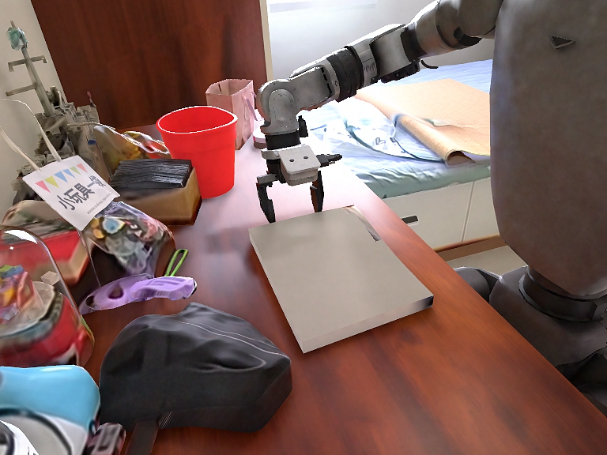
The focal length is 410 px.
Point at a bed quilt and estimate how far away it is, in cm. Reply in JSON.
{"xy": [356, 121], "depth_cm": 177.0}
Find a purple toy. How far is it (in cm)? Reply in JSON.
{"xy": [175, 287], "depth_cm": 43.8}
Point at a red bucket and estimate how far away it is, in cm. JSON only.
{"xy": [215, 170], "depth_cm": 71.3}
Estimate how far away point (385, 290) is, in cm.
48.3
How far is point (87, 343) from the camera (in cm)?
44.7
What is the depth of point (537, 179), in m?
0.389
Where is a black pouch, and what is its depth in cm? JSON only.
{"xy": [167, 355], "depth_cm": 38.2}
